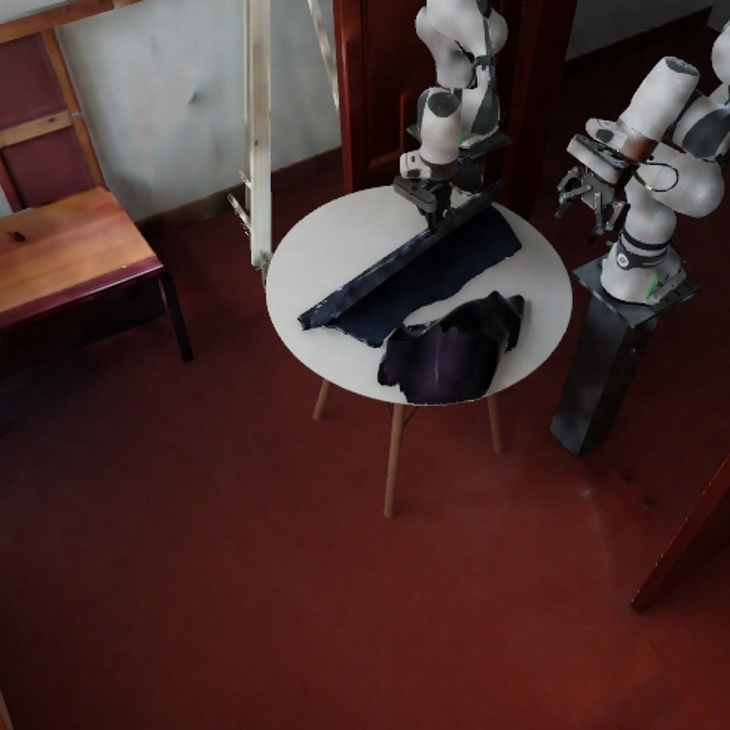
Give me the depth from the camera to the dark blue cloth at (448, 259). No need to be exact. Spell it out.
two hundred thirteen centimetres
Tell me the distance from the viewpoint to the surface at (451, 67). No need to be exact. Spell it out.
two hundred twenty-three centimetres
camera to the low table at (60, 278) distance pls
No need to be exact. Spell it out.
two hundred fifty centimetres
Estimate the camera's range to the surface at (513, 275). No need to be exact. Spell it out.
two hundred ten centimetres
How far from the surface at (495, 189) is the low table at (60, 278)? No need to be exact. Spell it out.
one hundred thirty-nine centimetres
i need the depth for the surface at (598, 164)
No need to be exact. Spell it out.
one hundred forty-four centimetres
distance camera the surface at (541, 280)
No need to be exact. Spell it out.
two hundred nine centimetres
